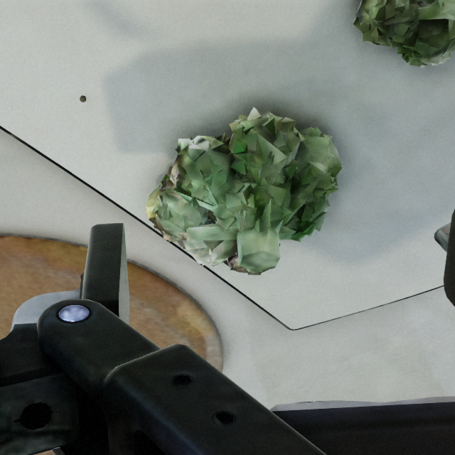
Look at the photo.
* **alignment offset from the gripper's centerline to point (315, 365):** 5 cm right, 13 cm down
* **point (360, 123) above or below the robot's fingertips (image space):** Above
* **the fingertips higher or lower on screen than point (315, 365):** Higher
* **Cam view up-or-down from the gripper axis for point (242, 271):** Down
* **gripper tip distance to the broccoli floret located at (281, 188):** 4 cm
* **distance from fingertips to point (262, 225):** 4 cm
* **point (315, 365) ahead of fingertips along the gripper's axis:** 13 cm
